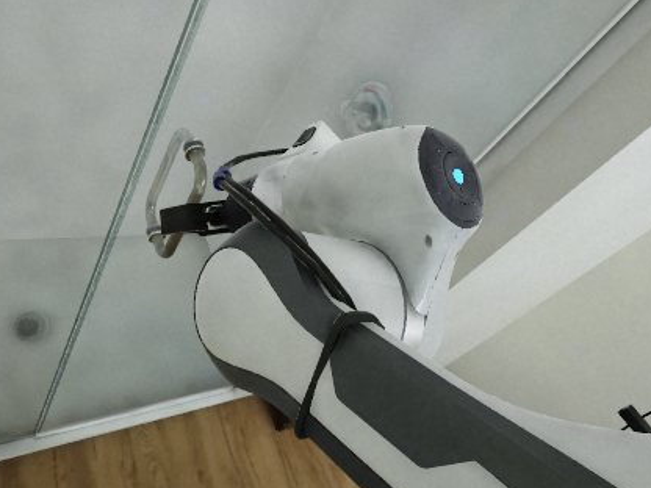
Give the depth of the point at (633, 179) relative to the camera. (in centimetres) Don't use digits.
One hundred ten centimetres

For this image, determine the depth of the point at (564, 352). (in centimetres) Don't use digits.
One hundred eighty-four centimetres

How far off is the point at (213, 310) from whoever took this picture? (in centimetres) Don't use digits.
Twenty-seven centimetres

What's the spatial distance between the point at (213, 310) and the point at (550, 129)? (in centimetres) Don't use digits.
Ninety-four centimetres

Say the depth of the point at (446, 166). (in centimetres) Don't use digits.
Thirty-one centimetres

